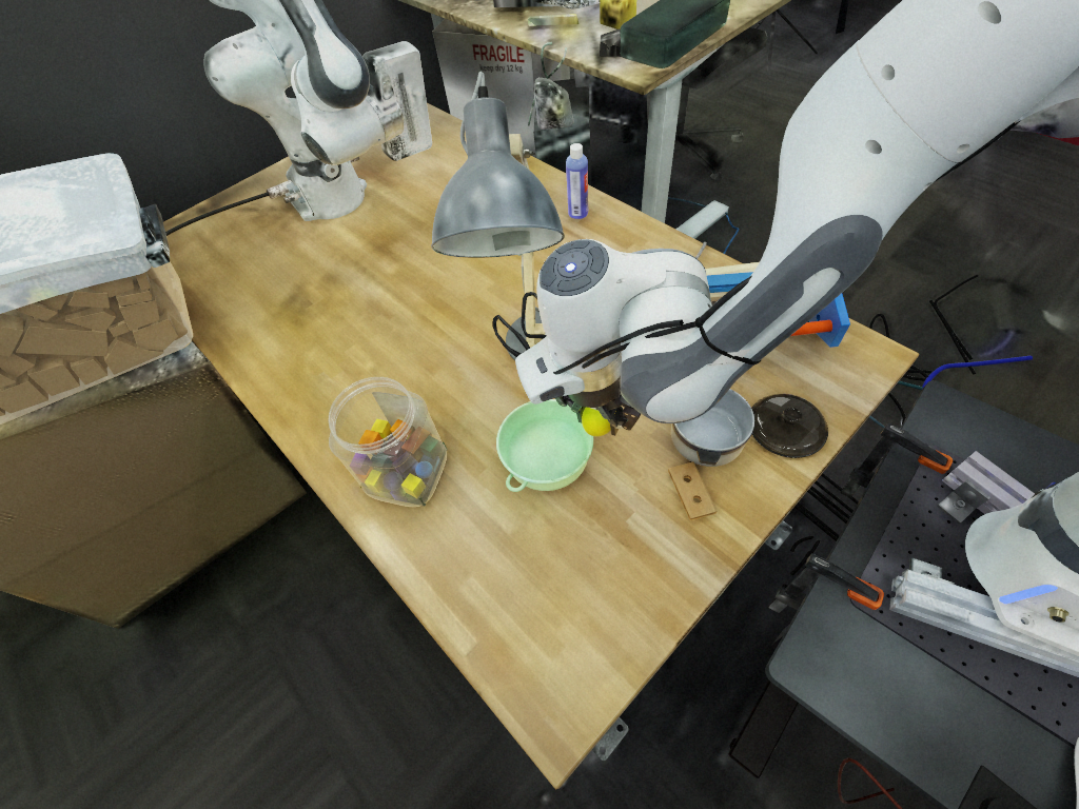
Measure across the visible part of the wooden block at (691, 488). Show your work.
Actual size ≈ 9.1 cm
Edges: (680, 464), (704, 517)
Size in the image = √((704 − 680)² + (517 − 464)²) = 58 px
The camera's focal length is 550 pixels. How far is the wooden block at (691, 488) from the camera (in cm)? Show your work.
Distance from the camera = focal length × actual size ÷ size in the image = 550 × 9.1 ÷ 58 = 86.3 cm
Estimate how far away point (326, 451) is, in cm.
96.9
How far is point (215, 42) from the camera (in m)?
1.764
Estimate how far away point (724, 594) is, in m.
1.503
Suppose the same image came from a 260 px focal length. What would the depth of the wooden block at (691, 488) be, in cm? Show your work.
Distance from the camera = focal length × actual size ÷ size in the image = 260 × 9.1 ÷ 58 = 40.8 cm
